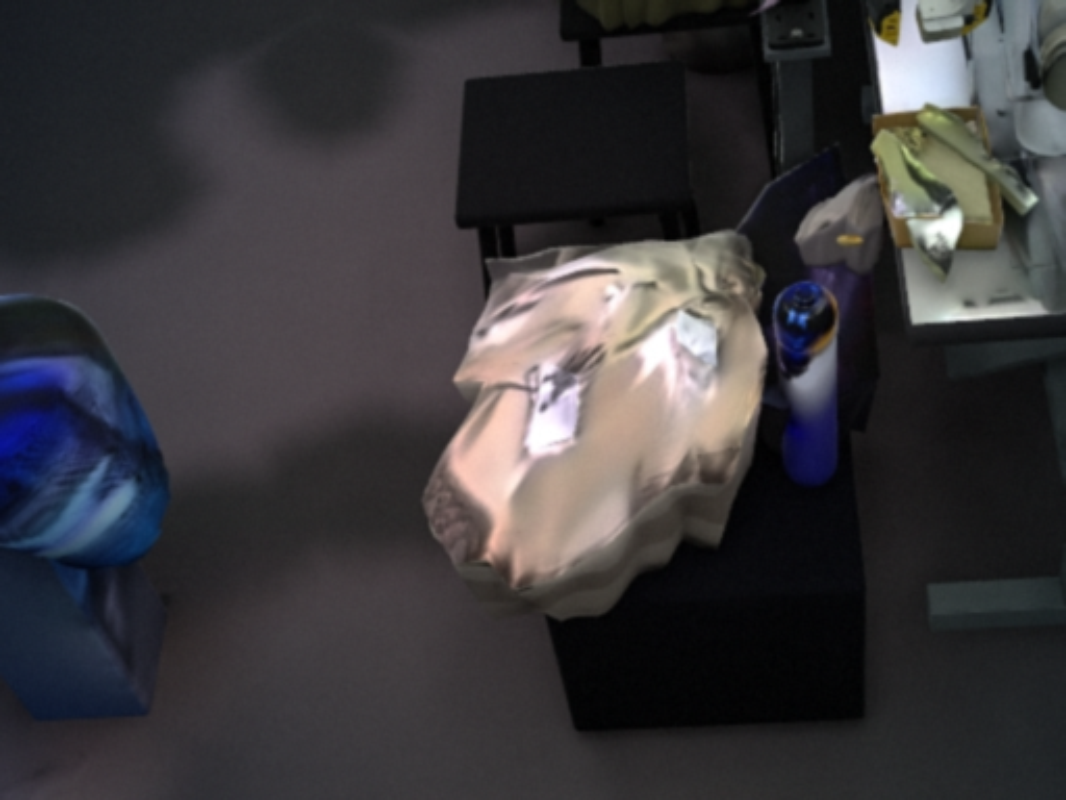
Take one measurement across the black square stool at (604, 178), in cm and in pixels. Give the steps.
Physical size ≈ 33.9 cm
Opposite edges: (456, 193), (691, 170)
Size in pixels = √((691 - 456)² + (193 - 170)²) = 236 px
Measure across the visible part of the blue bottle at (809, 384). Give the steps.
Physical size ≈ 6.8 cm
Opposite edges: (778, 384), (836, 384)
Size in pixels = 836 - 778 = 58 px
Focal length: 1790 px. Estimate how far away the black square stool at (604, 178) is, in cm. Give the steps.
Distance = focal length × physical size / size in pixels = 1790 × 33.9 / 236 = 257.1 cm
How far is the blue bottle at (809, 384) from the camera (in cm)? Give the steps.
Distance = focal length × physical size / size in pixels = 1790 × 6.8 / 58 = 209.9 cm
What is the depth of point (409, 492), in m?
2.780
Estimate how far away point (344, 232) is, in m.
3.149
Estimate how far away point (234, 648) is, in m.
2.649
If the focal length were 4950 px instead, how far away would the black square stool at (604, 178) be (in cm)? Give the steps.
Distance = focal length × physical size / size in pixels = 4950 × 33.9 / 236 = 711.0 cm
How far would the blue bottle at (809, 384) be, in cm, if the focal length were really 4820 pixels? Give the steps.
Distance = focal length × physical size / size in pixels = 4820 × 6.8 / 58 = 565.1 cm
